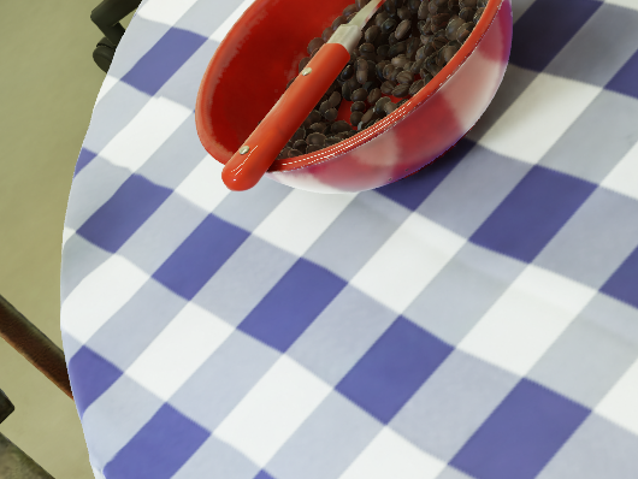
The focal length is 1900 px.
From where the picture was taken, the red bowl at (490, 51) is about 80.6 cm away.
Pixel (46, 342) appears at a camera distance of 115.5 cm.
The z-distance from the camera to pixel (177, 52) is 103.9 cm.
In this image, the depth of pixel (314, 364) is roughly 79.5 cm.
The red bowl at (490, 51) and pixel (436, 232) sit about 8.0 cm from each other.
